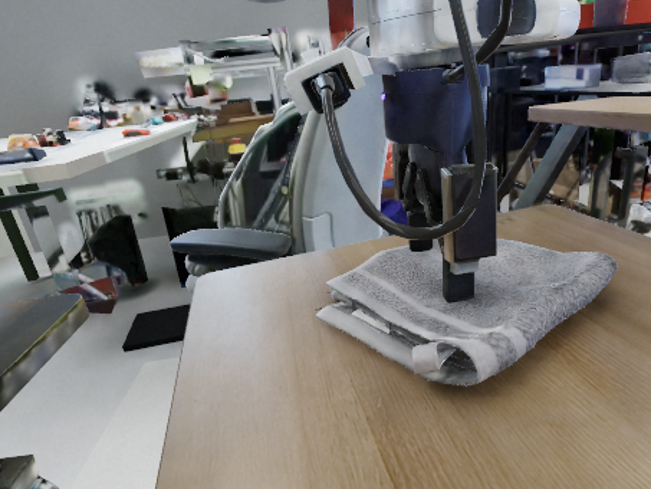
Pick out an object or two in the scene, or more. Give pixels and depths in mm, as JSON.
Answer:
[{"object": "tumbler", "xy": [608, 0], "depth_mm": 970}, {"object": "grey towel", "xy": [483, 343], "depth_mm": 218}]

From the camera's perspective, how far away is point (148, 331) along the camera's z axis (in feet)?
5.691

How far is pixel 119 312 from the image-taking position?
198.2 centimetres

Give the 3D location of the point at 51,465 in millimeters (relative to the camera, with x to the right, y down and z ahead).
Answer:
(-724, 589, 1201)

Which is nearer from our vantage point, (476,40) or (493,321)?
(476,40)

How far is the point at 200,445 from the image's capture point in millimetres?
232

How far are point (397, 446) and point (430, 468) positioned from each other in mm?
20

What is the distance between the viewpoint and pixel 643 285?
303mm

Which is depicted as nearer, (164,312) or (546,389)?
(546,389)

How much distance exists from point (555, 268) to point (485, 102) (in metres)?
0.143

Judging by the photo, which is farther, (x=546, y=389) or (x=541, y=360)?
(x=541, y=360)

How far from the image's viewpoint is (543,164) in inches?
20.43

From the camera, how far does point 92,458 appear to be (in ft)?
3.929

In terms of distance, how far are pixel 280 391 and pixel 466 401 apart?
11.2cm

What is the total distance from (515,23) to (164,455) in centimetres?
29.5

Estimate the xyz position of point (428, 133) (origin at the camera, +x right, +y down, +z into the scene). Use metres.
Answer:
(0.068, -0.073, 0.257)

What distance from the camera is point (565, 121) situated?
0.399 meters

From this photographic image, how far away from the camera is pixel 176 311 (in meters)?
1.860
